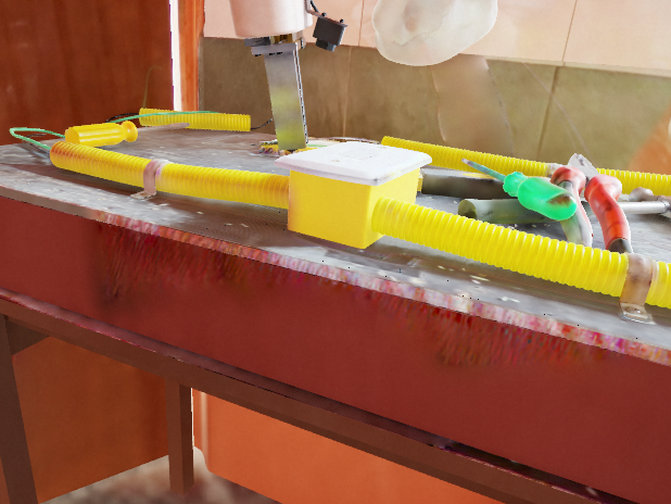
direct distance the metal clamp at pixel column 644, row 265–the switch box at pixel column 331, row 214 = 18.4 cm.
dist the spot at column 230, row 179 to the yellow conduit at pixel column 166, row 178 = 5.8 cm.
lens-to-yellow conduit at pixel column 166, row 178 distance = 39.2 cm.
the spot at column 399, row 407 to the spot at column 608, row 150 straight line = 58.5 cm.
